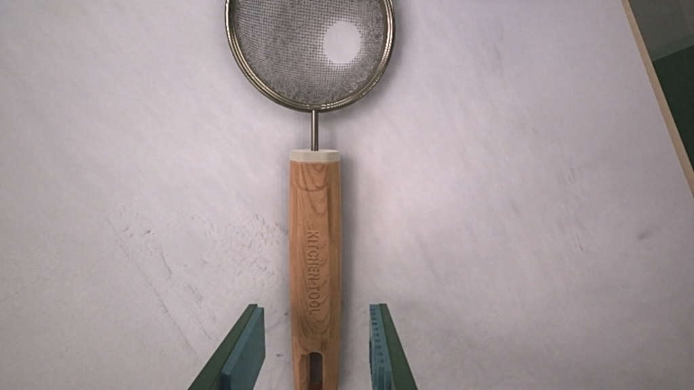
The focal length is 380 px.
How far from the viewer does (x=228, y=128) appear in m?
0.172

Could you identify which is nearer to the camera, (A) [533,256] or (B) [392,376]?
(B) [392,376]

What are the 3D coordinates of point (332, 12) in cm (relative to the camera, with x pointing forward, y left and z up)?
(16.5, 0.6, 8.0)

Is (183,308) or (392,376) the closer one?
(392,376)

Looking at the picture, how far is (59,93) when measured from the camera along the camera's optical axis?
0.558ft

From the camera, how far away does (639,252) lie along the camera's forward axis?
17.9 centimetres

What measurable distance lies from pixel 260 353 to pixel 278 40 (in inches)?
5.21

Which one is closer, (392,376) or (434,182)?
(392,376)

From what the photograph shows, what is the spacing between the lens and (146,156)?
0.174 metres

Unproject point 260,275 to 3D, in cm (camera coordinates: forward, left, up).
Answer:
(18.2, 4.2, -3.9)

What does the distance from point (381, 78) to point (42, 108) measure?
15.5 cm

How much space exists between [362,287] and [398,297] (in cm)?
1.9

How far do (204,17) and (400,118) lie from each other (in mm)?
98

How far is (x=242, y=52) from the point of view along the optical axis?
147 mm

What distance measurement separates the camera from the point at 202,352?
0.188 m

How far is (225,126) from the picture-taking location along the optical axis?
17.2 centimetres

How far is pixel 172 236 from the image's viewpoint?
0.180 meters

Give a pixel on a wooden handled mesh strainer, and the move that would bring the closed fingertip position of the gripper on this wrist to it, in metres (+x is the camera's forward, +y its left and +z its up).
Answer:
(316, 269), offset (0.005, 0.001, 0.025)
